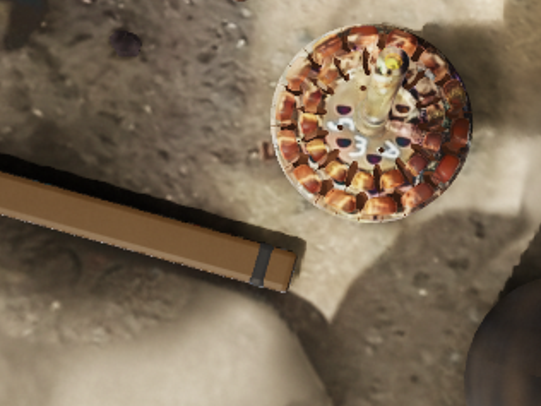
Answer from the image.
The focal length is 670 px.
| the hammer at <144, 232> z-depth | 42 cm |
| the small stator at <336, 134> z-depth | 43 cm |
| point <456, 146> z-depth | 43 cm |
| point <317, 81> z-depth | 44 cm |
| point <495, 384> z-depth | 35 cm |
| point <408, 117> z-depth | 43 cm |
